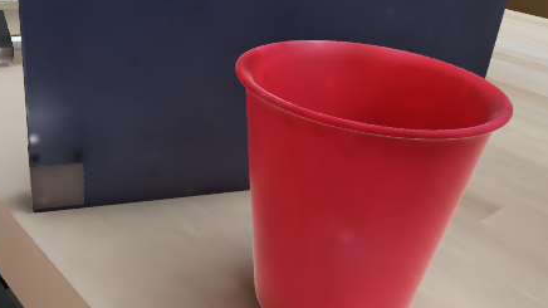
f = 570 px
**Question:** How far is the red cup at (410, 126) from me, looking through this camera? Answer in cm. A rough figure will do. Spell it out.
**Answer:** Twenty centimetres

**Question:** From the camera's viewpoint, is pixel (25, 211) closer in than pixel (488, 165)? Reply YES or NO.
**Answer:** YES

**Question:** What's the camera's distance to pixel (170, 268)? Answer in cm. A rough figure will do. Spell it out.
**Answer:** Twenty-one centimetres

